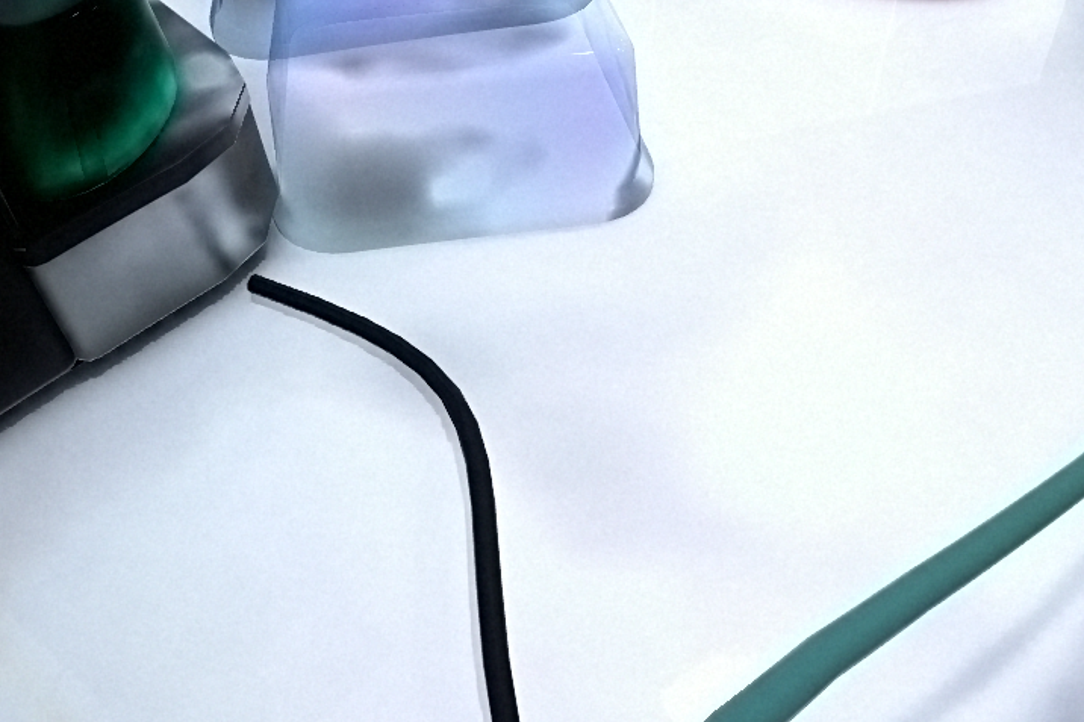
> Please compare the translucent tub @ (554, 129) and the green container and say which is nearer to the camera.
Measured from the camera, the closer of the translucent tub @ (554, 129) and the green container is the green container.
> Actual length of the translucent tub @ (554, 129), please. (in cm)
In the real world, the longest dimension of the translucent tub @ (554, 129) is about 10.8 cm.
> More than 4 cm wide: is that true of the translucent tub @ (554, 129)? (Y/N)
Y.
